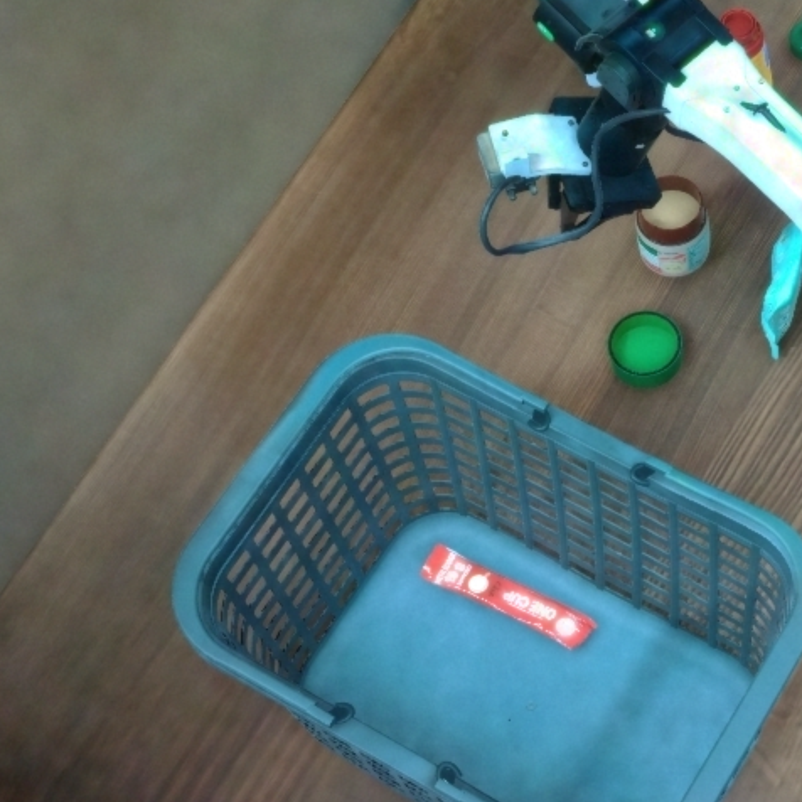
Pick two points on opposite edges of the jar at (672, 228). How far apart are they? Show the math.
True size: about 9.5 cm
Edges: (672, 175), (672, 275)
Apparent size = 275 - 175 = 100 px
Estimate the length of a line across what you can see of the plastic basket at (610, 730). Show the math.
True size: about 44.2 cm
Edges: (247, 459), (751, 750)
Apparent size = sqrt((751 - 247)^2 + (750 - 459)^2) = 582 px
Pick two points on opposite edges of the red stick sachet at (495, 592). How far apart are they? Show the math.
True size: about 15.4 cm
Edges: (428, 559), (586, 636)
Apparent size = sqrt((586 - 428)^2 + (636 - 559)^2) = 176 px
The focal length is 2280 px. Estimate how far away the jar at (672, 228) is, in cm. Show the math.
Depth = focal length * true size / apparent size = 2280 * 9.5 / 100 = 216.6 cm
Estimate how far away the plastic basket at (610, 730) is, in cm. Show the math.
Depth = focal length * true size / apparent size = 2280 * 44.2 / 582 = 173.2 cm
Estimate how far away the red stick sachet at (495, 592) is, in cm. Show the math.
Depth = focal length * true size / apparent size = 2280 * 15.4 / 176 = 199.5 cm
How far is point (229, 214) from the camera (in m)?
2.109
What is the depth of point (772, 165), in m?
1.595
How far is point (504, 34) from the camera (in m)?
2.273
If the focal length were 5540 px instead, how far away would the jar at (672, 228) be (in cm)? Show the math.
Depth = focal length * true size / apparent size = 5540 * 9.5 / 100 = 526.3 cm
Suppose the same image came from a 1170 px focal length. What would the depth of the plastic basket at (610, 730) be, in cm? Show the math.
Depth = focal length * true size / apparent size = 1170 * 44.2 / 582 = 88.9 cm
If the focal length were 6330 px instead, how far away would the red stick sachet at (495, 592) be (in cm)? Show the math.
Depth = focal length * true size / apparent size = 6330 * 15.4 / 176 = 553.9 cm
